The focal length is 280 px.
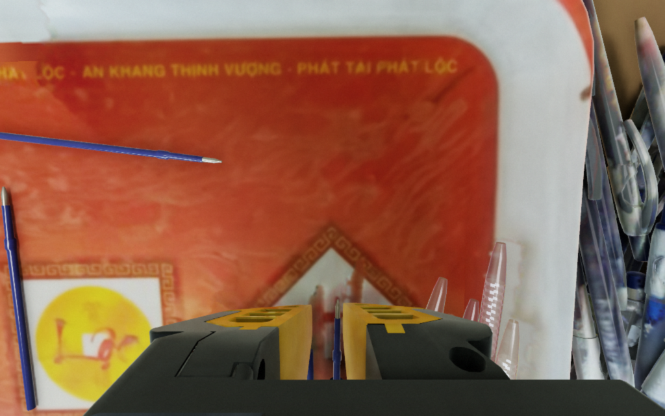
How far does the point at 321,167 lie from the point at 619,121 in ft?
0.41

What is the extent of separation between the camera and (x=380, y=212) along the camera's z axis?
12.8 centimetres

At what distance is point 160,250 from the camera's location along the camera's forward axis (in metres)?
0.13

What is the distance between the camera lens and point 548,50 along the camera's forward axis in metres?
0.10

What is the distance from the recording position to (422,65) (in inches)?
4.79

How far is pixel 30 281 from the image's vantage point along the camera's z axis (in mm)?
131

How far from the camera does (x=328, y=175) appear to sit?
12.6 cm

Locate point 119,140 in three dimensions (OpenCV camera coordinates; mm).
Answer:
(-97, -31, 125)

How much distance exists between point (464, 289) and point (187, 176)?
140 mm

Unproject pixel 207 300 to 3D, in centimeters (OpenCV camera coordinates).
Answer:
(-6.0, 4.4, 13.2)

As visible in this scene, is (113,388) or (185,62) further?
(185,62)

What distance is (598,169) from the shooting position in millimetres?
107

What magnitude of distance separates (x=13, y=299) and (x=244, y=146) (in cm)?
13.0

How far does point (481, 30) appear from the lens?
11.6cm

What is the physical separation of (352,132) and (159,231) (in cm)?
10.1

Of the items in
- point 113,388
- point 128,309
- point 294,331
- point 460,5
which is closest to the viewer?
point 113,388
